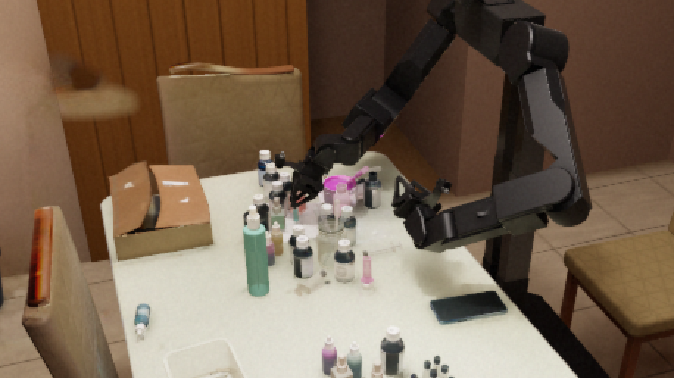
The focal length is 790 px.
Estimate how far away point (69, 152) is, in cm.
312.7
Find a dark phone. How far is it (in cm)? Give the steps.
Pixel: (477, 309)
Edge pixels: (433, 313), (503, 301)
Apparent span = √((503 − 433)² + (313 − 301)²) = 71 px
Physical span ≈ 16.5 cm
Depth = focal length × physical span ÷ apparent span = 790 × 16.5 ÷ 71 = 183.6 cm
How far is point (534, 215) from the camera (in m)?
1.576
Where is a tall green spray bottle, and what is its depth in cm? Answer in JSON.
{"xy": [259, 261], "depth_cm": 175.2}
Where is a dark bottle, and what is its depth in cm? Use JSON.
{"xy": [345, 274], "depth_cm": 183.3}
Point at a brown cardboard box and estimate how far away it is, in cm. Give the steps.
Pixel: (131, 186)
Edge pixels: (113, 214), (205, 197)
Apparent span = √((205 − 113)² + (214 − 197)²) = 94 px
Physical span ≈ 23.2 cm
Depth = focal length × physical span ÷ apparent span = 790 × 23.2 ÷ 94 = 195.0 cm
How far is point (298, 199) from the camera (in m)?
2.062
